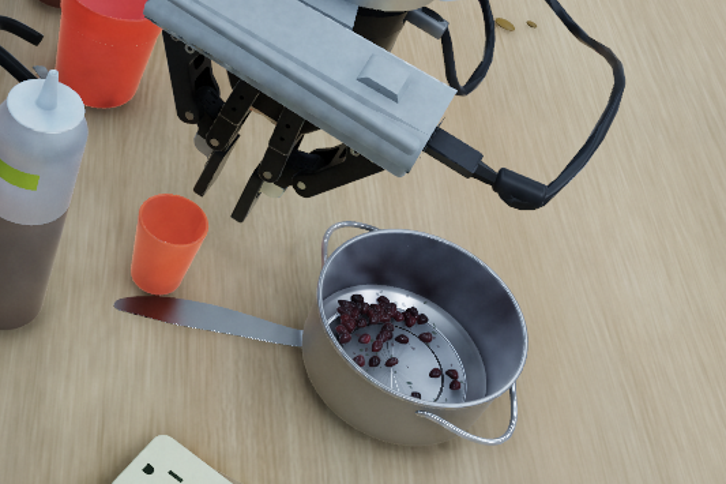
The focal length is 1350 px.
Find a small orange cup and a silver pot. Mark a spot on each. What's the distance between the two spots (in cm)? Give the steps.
Small orange cup: pixel (164, 220), depth: about 79.6 cm
Silver pot: pixel (484, 330), depth: about 79.6 cm
Difference across the image: about 20.0 cm
Depth difference = 79.6 - 79.6 = 0.0 cm
Total distance = sqrt(difference across the image^2 + depth difference^2) = sqrt(20.0^2 + 0.0^2) = 20.0 cm
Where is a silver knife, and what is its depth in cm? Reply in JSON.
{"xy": [225, 322], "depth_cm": 78.9}
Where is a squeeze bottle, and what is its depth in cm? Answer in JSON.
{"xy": [10, 209], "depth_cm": 68.4}
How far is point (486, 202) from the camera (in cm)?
92.4
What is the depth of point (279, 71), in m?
0.556
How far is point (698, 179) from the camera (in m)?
0.997
